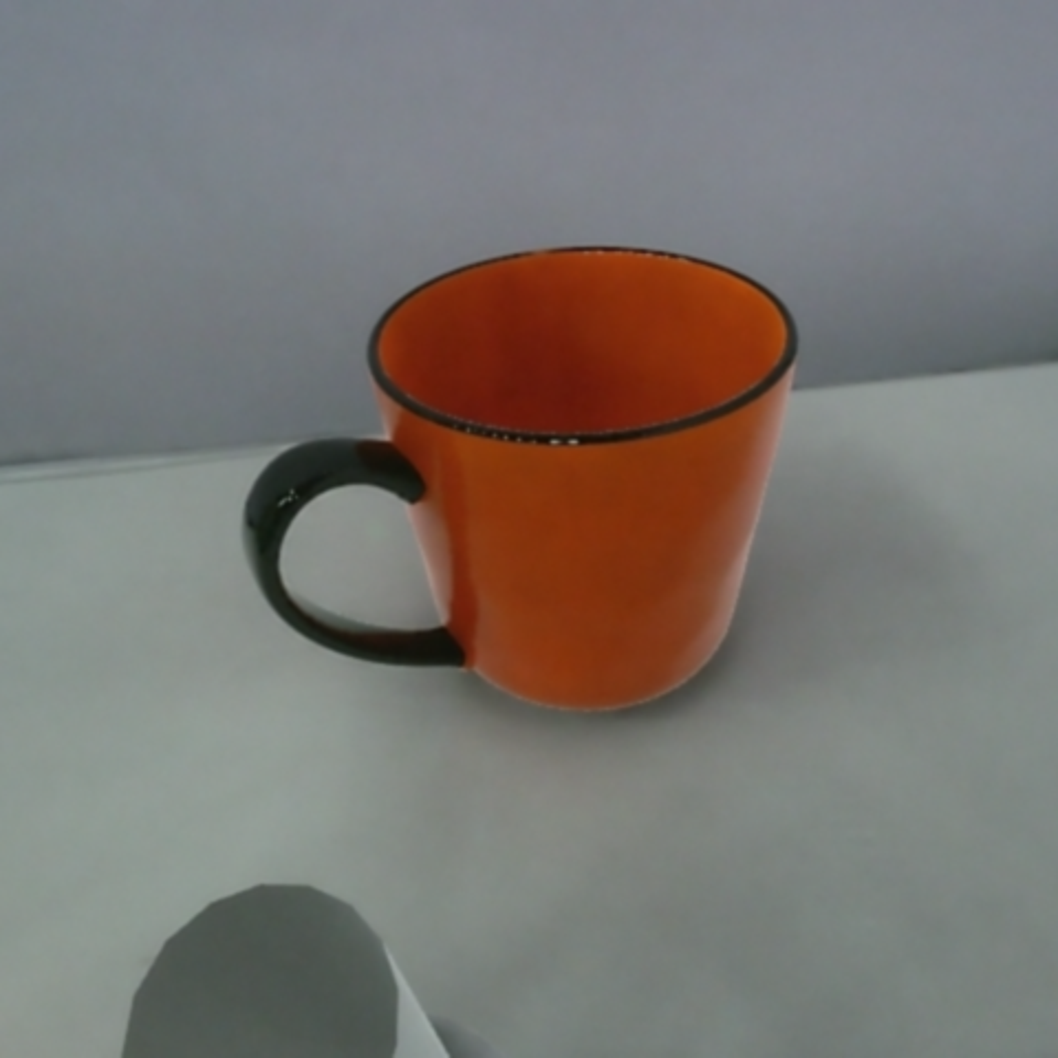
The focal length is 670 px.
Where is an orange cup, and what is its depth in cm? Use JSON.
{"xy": [552, 527], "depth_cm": 12.2}
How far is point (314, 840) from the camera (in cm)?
15.0
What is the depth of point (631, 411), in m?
0.20
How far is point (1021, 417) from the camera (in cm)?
26.6
